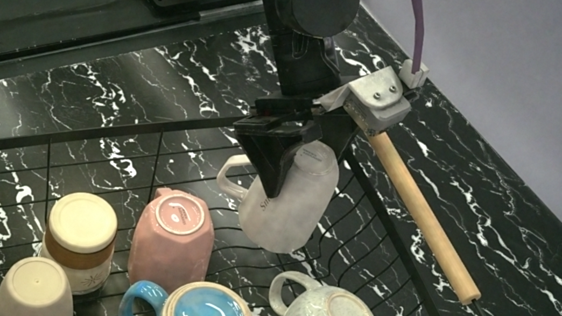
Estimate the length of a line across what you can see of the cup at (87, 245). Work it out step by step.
Real span ≈ 7.1 cm
Edges: (44, 233), (113, 252)
Span in the image = √((113 - 44)² + (252 - 233)²) = 72 px
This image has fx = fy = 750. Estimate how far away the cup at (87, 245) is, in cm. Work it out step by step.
Distance from the camera = focal length × real span / span in the image = 750 × 7.1 / 72 = 74.0 cm
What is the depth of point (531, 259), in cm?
99.8
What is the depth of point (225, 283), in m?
0.859
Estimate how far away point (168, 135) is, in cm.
97.7
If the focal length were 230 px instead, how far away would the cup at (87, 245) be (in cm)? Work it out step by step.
Distance from the camera = focal length × real span / span in the image = 230 × 7.1 / 72 = 22.7 cm
